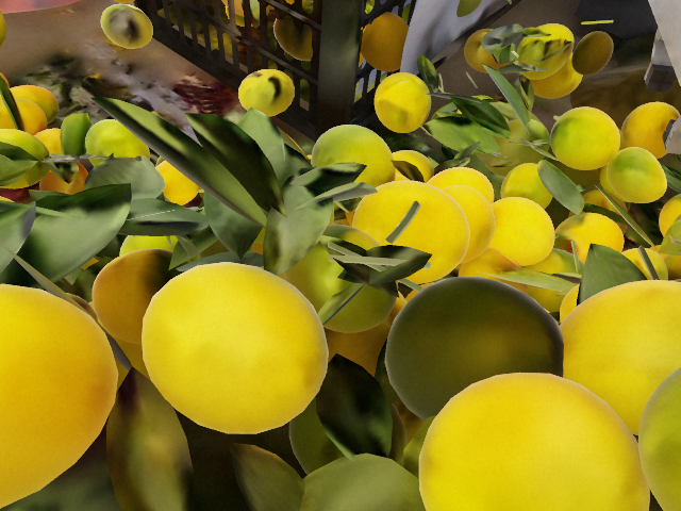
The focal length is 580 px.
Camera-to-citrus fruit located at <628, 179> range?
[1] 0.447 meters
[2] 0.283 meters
1
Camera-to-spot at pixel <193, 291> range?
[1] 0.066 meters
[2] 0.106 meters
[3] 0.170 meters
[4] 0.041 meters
3
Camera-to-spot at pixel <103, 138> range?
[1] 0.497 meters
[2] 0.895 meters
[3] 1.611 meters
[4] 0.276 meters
1
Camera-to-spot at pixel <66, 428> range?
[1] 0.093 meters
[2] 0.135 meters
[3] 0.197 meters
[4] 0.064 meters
2
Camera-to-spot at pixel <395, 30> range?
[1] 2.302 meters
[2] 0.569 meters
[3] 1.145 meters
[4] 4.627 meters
2
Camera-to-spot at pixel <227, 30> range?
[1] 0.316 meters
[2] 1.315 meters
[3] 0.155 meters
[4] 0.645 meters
4
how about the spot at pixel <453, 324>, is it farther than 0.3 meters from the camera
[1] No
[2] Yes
1
